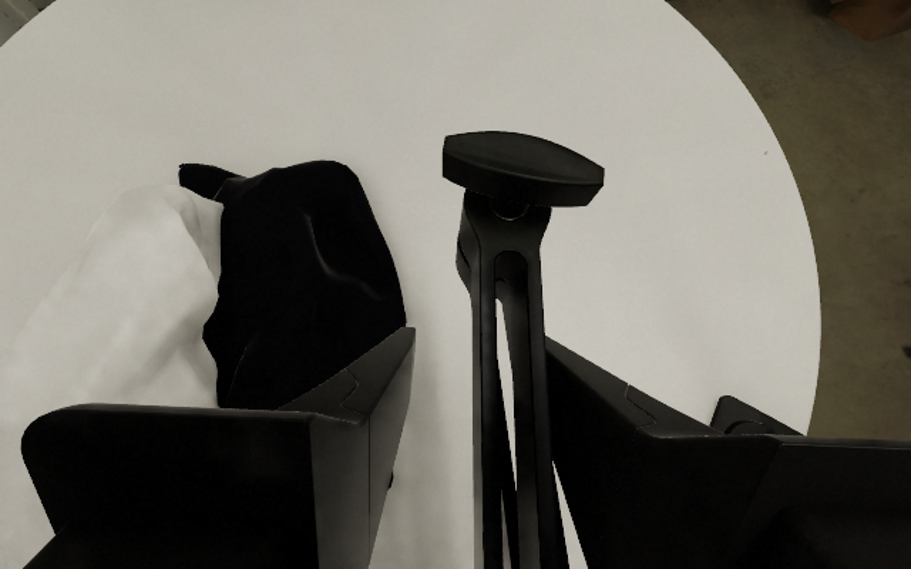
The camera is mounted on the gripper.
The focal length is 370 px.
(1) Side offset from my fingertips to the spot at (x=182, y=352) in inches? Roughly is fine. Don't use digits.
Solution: Left: six inches.
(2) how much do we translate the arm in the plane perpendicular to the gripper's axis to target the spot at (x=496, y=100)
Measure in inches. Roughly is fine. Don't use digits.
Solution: Right: two inches and up: four inches.
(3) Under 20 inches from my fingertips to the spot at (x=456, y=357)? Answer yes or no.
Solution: Yes.
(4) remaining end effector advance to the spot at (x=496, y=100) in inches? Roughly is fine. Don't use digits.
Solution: Fourteen inches.
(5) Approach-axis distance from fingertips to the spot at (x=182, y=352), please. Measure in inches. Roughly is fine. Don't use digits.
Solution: Four inches.
